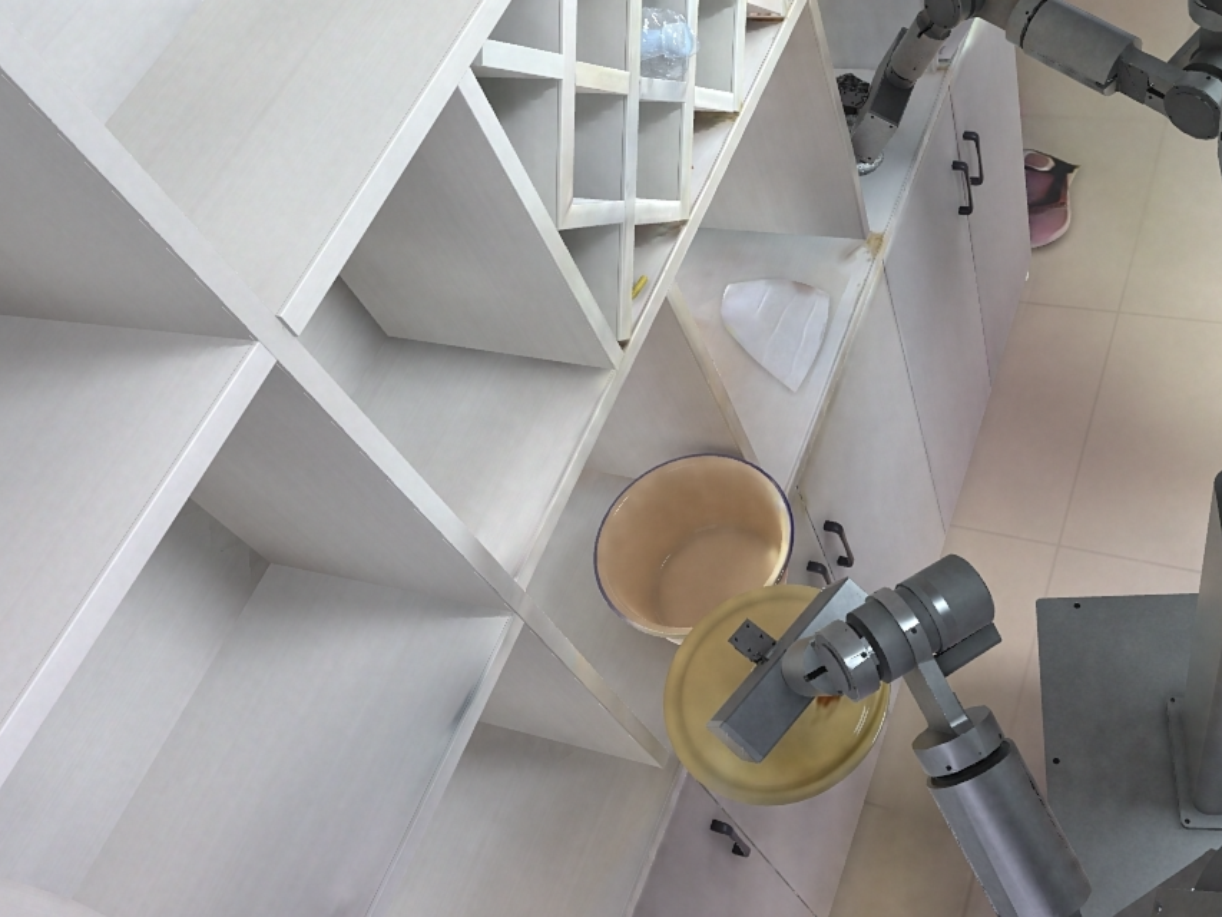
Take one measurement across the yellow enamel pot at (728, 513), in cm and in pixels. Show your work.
True span ~ 23.4 cm
Edges: (601, 593), (782, 490)
Span in the image = sqrt((782 - 601)**2 + (593 - 490)**2) = 208 px
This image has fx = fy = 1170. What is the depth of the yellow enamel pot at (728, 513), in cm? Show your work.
Distance = focal length * true span / span in the image = 1170 * 23.4 / 208 = 131.6 cm
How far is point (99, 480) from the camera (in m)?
0.665
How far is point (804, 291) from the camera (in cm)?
162.5
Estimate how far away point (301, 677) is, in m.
1.015
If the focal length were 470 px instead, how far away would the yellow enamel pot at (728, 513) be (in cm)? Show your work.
Distance = focal length * true span / span in the image = 470 * 23.4 / 208 = 52.9 cm
